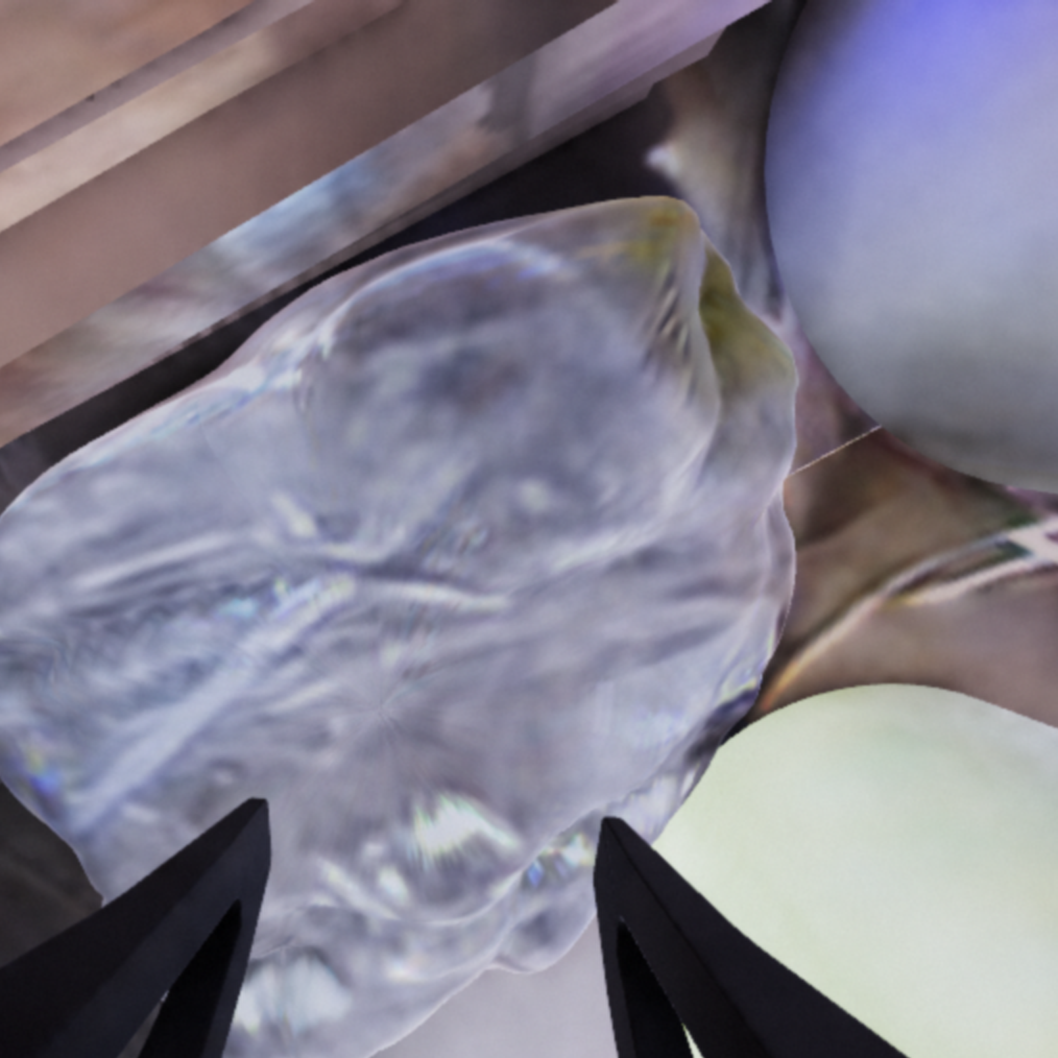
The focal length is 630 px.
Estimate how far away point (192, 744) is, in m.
0.212
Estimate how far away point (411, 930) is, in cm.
19.3
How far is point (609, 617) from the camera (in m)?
0.187
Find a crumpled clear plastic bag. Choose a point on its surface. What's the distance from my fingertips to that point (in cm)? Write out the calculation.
Where the fingertips would meet: at (433, 837), depth ≈ 10.6 cm
Crumpled clear plastic bag: at (409, 649), depth ≈ 19.9 cm
Ahead = object depth − fingertip depth = 19.9 − 10.6 = 9.3 cm
Right of the fingertips ≈ -1.0 cm
Down from the fingertips ≈ -1.7 cm
Distance = √(ahead² + right² + down²) = √(9.3² + (-1.0)² + (-1.7)²) = 9.5 cm
